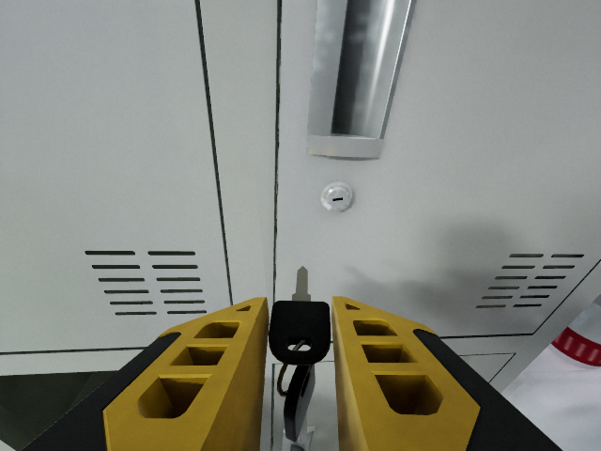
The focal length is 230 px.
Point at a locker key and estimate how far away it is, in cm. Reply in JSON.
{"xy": [288, 318], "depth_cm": 8.5}
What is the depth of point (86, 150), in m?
0.113
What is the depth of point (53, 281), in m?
0.150
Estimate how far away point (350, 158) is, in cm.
12.5
